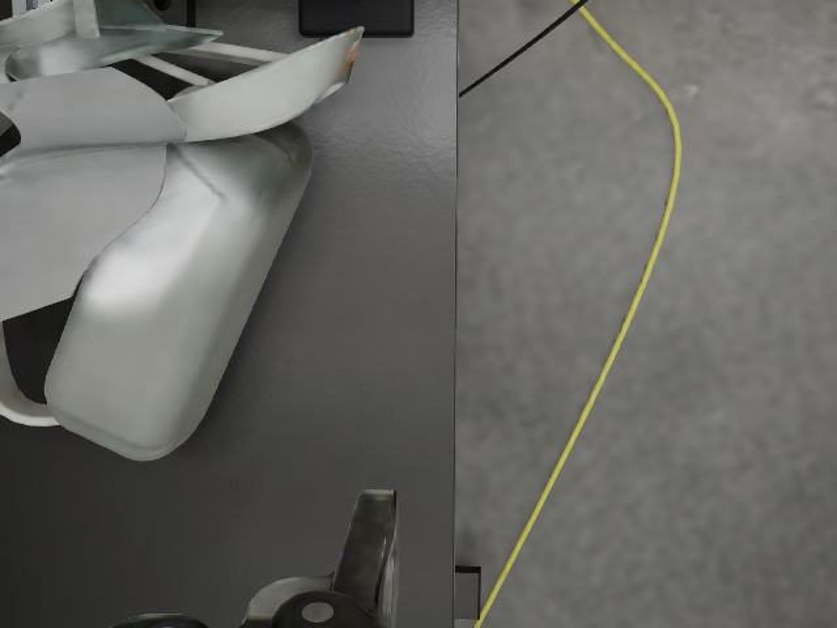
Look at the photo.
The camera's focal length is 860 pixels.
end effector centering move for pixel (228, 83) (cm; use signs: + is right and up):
[-12.7, 8.7]
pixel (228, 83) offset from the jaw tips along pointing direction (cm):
20.2
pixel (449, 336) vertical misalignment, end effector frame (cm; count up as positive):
-4.0
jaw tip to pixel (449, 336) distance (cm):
28.8
